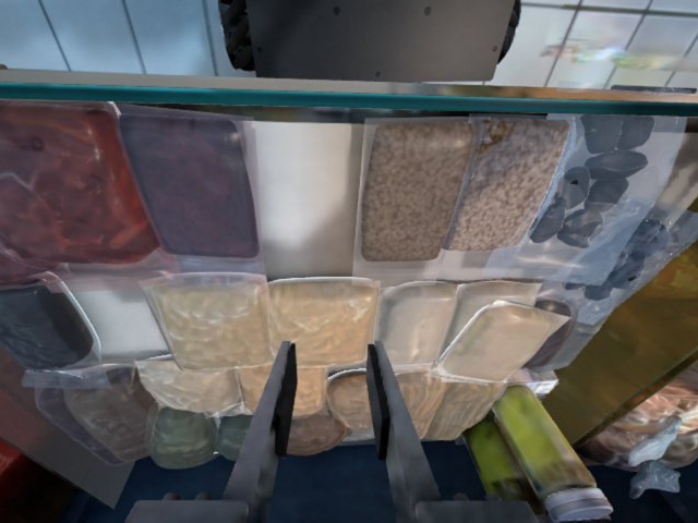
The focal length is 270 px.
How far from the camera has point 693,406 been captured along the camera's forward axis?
0.389 meters

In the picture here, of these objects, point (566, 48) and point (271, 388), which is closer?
point (271, 388)

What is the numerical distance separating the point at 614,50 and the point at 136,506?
1390 millimetres

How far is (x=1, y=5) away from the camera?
0.638 m

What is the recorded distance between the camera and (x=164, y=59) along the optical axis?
747mm

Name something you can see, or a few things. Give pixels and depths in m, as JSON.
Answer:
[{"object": "brownish vacuum-sealed bag", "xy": [128, 405], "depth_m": 0.306}, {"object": "cream vacuum-sealed bag", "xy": [494, 339], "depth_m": 0.275}]

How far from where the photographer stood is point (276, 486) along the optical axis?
0.472 meters

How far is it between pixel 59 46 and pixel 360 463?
1.297m

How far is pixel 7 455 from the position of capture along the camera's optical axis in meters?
0.307

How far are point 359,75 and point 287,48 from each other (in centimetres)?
16.4

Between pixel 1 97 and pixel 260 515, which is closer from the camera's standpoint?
pixel 260 515

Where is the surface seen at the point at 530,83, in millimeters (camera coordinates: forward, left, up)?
(918, -572, 573)

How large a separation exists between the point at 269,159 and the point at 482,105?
0.146 m

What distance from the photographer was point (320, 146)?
20.6 cm

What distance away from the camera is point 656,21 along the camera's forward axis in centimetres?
86.7

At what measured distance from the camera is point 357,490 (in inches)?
18.94

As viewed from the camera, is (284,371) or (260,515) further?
(284,371)

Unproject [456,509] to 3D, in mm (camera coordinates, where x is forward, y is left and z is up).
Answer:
(65, -24, -58)
